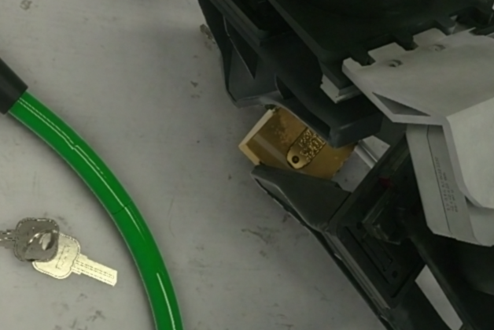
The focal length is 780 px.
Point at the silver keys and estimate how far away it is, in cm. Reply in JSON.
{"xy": [58, 249], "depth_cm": 36.4}
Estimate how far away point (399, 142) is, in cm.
33.4
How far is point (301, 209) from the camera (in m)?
0.335
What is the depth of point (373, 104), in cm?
27.7
